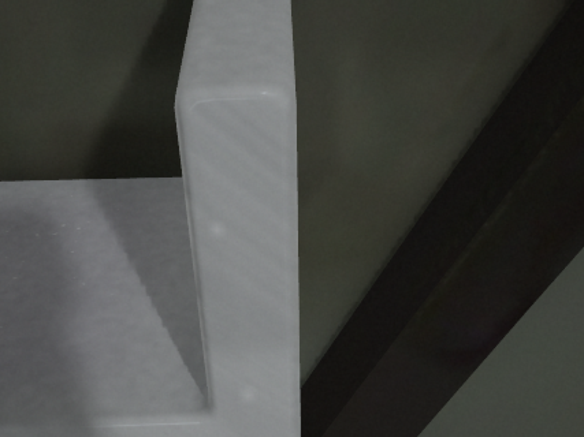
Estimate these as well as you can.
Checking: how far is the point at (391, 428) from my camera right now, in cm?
25.1 cm
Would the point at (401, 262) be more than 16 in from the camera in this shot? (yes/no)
no
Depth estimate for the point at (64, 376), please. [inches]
6.7 in
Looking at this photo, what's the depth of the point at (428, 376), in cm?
23.6 cm
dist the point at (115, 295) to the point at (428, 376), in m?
0.099 m
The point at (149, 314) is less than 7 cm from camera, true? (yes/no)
no
